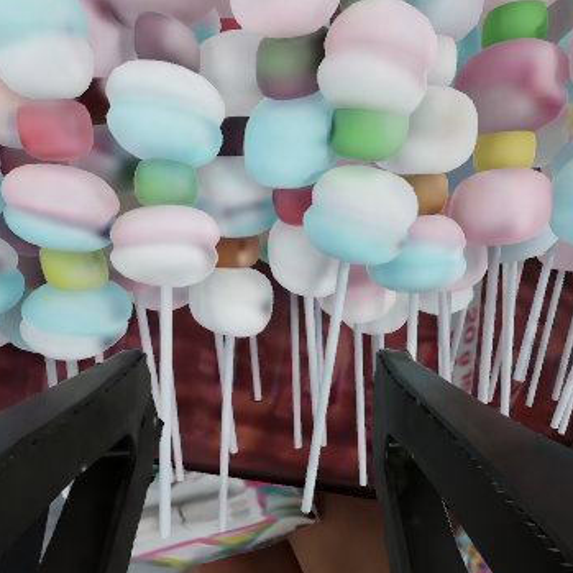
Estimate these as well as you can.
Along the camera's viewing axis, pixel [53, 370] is 176 millimetres out.
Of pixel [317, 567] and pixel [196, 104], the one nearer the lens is pixel [196, 104].
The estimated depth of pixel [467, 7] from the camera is 124 millimetres.
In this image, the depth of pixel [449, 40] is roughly 131 millimetres.
